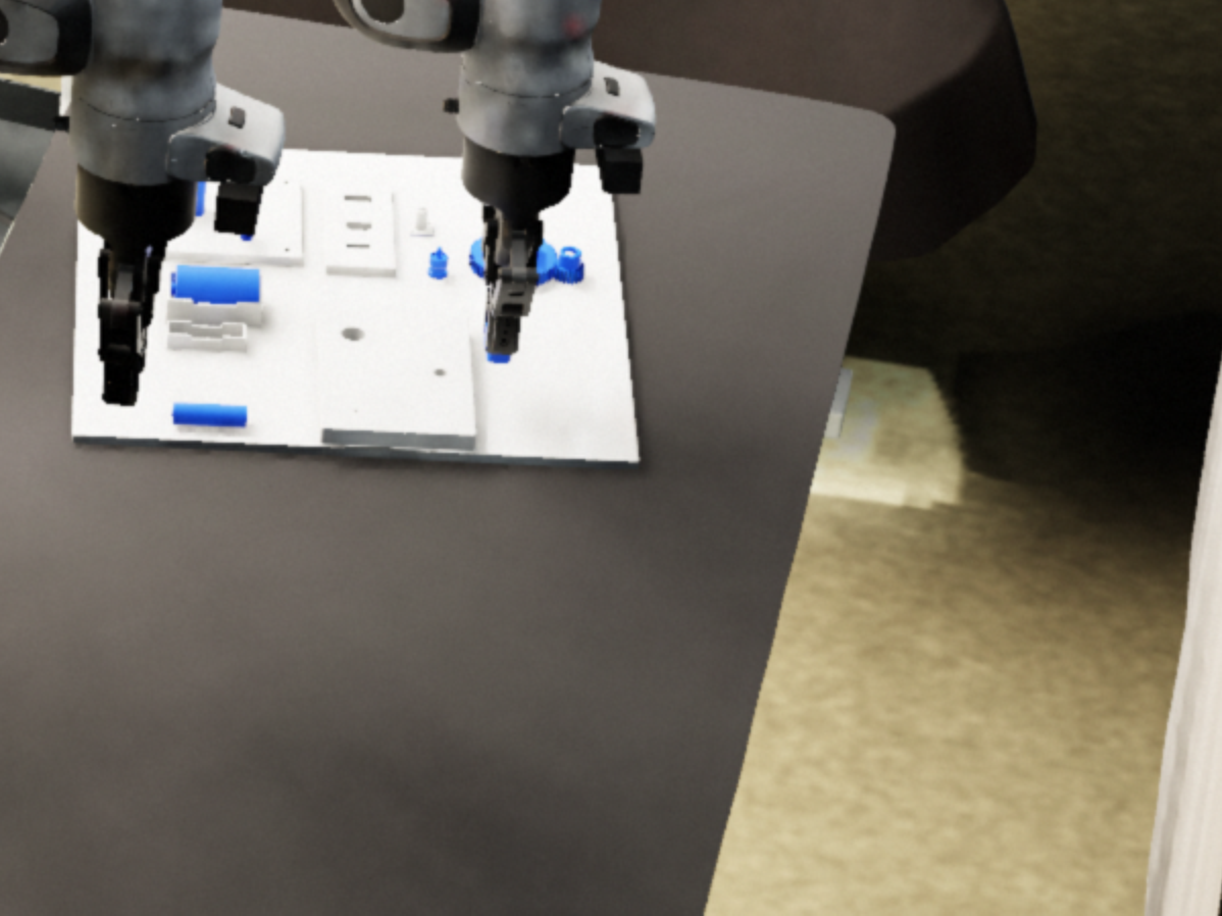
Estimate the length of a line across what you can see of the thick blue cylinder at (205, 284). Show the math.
True size ≈ 6.0 cm
Endpoints: (171, 284), (259, 284)
Size in pixels = 259 - 171 = 88 px
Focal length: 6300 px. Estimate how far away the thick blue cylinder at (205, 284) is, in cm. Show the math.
Distance from the camera = focal length * true size / size in pixels = 6300 * 6.0 / 88 = 429.5 cm
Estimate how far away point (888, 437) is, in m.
5.762
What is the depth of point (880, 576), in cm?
557.3
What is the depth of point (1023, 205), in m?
6.131
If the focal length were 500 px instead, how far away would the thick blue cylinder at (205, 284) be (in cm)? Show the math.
Distance from the camera = focal length * true size / size in pixels = 500 * 6.0 / 88 = 34.1 cm
